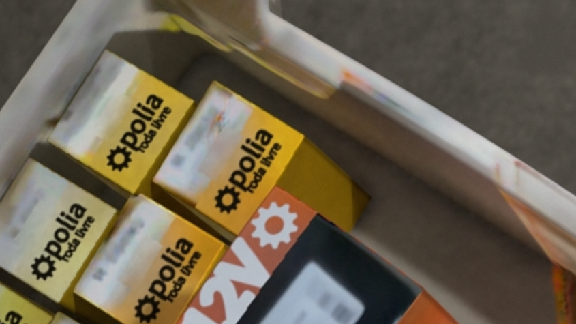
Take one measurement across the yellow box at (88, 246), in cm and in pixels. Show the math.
Real size ≈ 4.8 cm
Endpoints: (55, 302), (113, 208)
Size in the image = √((113 − 55)² + (302 − 208)²) = 110 px
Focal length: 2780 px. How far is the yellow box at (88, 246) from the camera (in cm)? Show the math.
Distance from the camera = focal length × real size / size in the image = 2780 × 4.8 / 110 = 121.3 cm
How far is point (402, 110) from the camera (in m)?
1.184
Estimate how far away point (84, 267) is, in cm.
121.5
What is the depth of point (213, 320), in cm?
107.1
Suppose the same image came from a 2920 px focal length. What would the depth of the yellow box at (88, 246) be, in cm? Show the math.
Distance from the camera = focal length × real size / size in the image = 2920 × 4.8 / 110 = 127.4 cm
